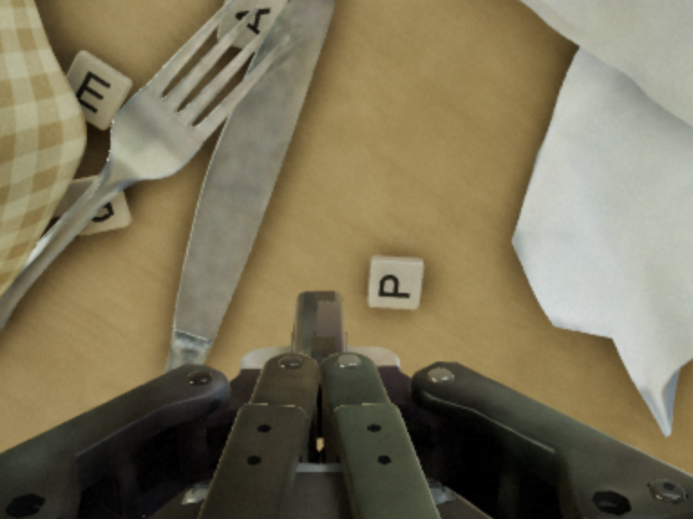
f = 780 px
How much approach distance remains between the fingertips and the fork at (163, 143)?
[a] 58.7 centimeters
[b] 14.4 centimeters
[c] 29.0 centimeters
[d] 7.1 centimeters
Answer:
[d] 7.1 centimeters
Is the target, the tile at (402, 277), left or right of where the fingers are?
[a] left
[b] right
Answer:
[b] right
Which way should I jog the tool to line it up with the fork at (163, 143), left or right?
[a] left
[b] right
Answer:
[a] left
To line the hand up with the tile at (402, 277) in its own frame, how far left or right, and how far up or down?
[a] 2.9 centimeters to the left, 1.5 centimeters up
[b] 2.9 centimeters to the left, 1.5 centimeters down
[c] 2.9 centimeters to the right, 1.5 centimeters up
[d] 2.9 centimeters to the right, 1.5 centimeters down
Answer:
[d] 2.9 centimeters to the right, 1.5 centimeters down
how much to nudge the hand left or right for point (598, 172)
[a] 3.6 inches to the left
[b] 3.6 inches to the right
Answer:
[b] 3.6 inches to the right
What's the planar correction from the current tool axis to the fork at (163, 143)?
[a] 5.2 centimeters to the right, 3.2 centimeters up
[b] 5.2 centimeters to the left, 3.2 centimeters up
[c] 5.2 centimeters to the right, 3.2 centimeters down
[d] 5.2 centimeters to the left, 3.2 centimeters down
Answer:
[b] 5.2 centimeters to the left, 3.2 centimeters up
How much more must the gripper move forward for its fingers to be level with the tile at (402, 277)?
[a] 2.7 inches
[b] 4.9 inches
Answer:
[a] 2.7 inches
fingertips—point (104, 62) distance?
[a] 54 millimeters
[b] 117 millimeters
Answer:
[b] 117 millimeters
